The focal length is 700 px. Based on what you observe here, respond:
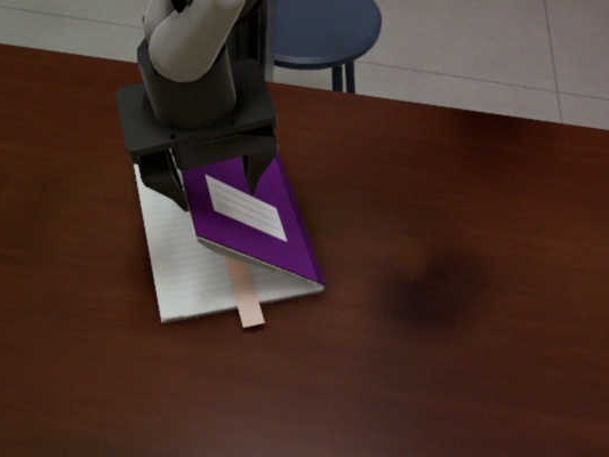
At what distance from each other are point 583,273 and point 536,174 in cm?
13.2

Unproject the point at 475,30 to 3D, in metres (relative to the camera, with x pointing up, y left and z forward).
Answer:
(0.627, -0.542, 2.191)

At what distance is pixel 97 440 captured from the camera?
1.738 feet

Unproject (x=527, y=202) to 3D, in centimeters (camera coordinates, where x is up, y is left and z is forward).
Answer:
(2.7, -23.1, 71.6)

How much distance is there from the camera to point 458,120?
79.0 cm

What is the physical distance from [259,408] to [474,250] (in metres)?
0.261

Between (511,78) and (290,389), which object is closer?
(290,389)

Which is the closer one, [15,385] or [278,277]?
[15,385]

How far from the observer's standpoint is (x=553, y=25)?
2.240 metres

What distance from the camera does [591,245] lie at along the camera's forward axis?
0.686 meters

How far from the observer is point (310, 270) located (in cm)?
61.3

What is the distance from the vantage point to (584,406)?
574 mm

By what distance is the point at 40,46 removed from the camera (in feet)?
6.504

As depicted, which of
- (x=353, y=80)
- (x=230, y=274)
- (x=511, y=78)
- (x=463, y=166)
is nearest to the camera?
(x=230, y=274)

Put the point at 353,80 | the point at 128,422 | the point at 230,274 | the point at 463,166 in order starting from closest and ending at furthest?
the point at 128,422 → the point at 230,274 → the point at 463,166 → the point at 353,80

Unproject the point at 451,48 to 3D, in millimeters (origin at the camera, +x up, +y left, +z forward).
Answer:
(550, -451, 2120)

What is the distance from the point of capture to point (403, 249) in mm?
666

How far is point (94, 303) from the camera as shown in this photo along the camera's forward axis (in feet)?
1.986

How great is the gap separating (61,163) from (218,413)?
1.031ft

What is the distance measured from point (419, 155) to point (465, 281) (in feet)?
0.543

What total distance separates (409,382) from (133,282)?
0.838 ft

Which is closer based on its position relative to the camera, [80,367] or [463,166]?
[80,367]

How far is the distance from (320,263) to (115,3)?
1.751 m
